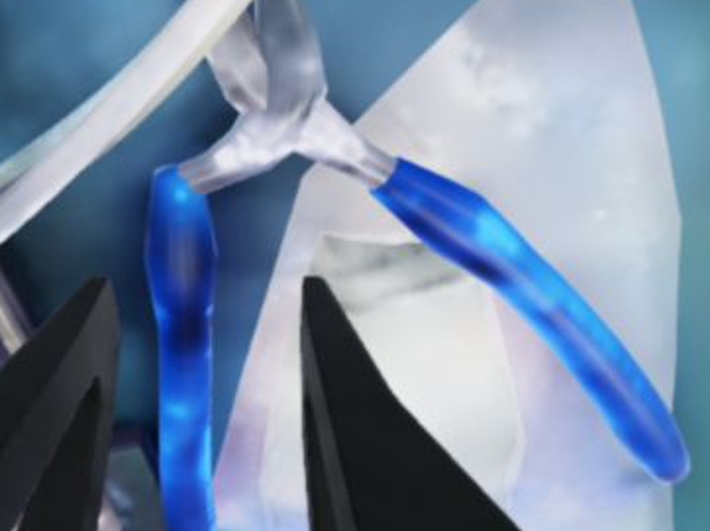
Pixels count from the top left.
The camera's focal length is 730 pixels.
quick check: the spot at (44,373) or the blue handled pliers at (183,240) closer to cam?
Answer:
the spot at (44,373)
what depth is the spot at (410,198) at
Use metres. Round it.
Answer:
0.11 m
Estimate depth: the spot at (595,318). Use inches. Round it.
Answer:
5 in
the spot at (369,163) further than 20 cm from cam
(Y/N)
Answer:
N
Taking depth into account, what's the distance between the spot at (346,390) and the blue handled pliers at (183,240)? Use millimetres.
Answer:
41 mm
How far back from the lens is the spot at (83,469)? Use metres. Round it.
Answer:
0.10 m
